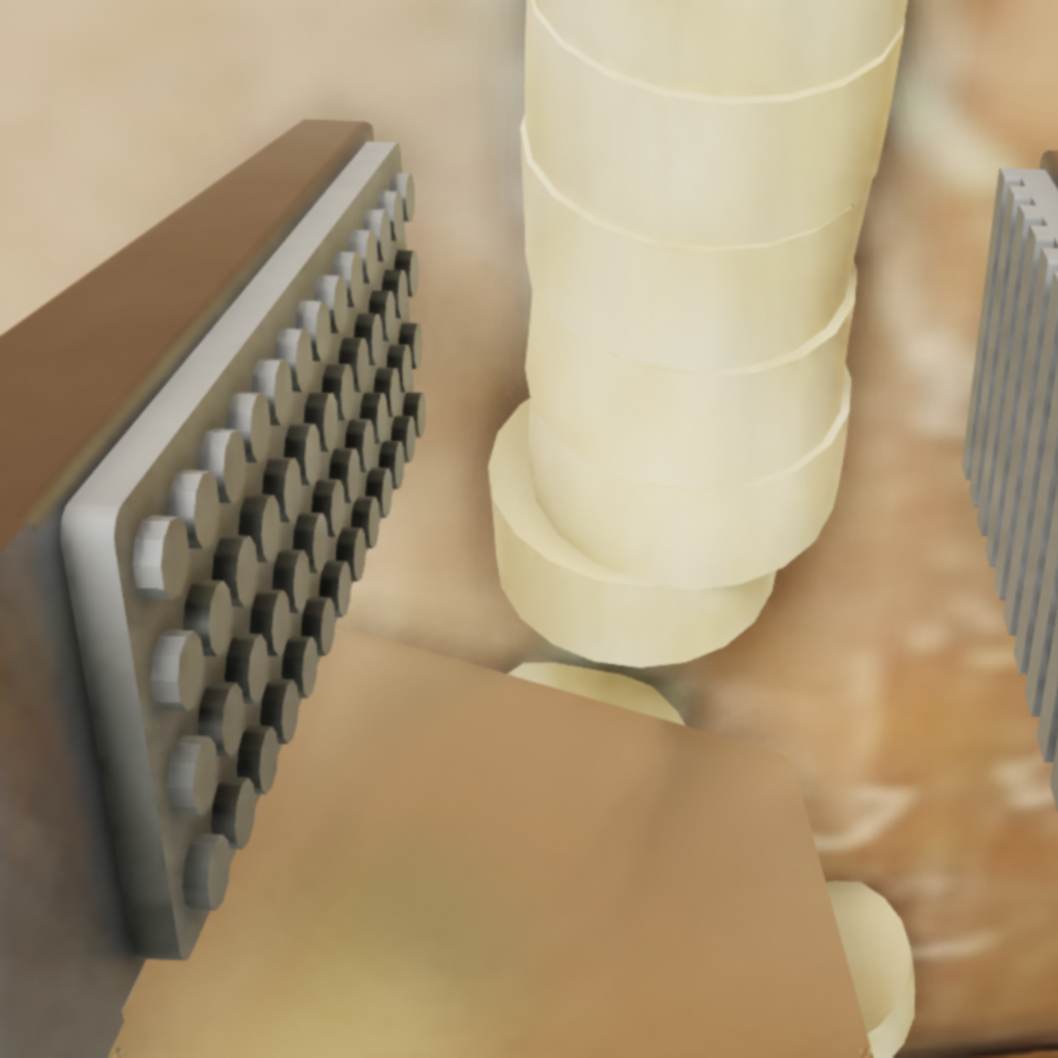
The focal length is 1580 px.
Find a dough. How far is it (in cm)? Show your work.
Location: (626, 153)
Edges: (524, 116), (884, 141)
Size in the image = √((884 - 524)² + (141 - 116)²) = 361 px
Physical size ≈ 2.3 cm
Distance from the camera = focal length · physical size / size in the image = 1580 · 2.3 / 361 = 10.1 cm
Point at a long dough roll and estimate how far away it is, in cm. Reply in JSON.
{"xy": [722, 536], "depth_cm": 12.1}
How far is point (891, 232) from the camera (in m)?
0.130
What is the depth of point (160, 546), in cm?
5.9
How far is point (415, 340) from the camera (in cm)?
10.7
